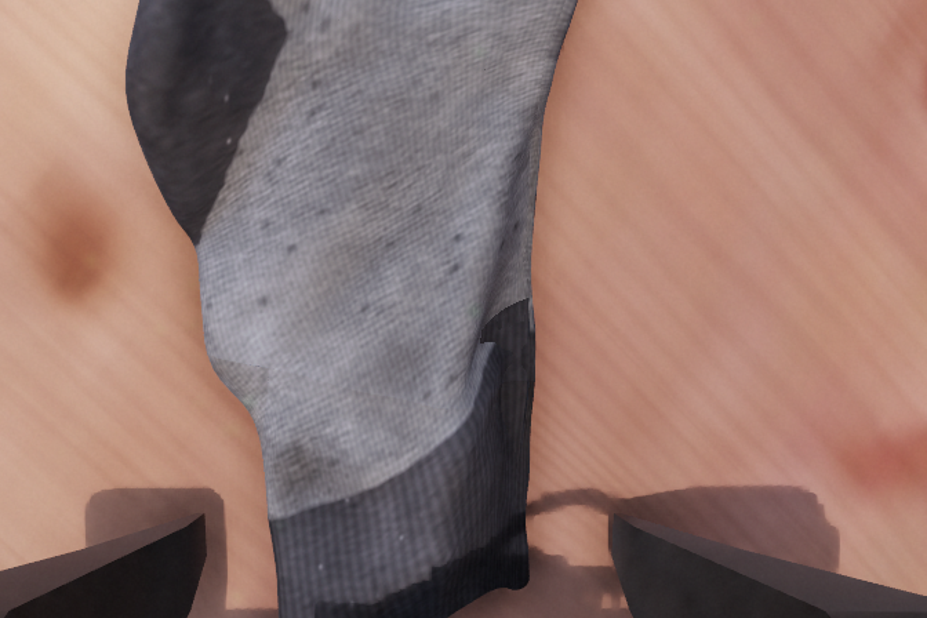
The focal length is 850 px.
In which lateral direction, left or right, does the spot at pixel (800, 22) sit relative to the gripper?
right
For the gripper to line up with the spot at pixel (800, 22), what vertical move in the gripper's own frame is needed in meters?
0.106 up
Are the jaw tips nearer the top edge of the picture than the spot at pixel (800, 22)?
no
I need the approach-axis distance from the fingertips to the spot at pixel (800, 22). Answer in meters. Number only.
0.011
